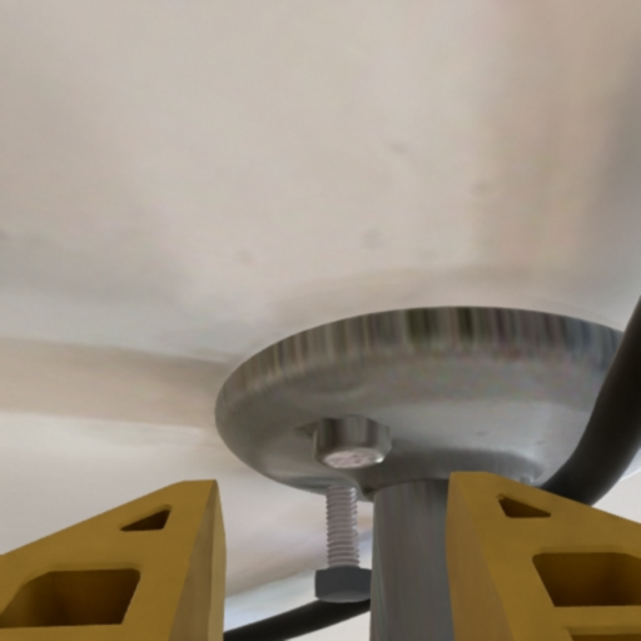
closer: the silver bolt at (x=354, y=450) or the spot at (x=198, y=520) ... the spot at (x=198, y=520)
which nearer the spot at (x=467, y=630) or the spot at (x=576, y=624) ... the spot at (x=576, y=624)
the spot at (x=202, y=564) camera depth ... 8.0 centimeters
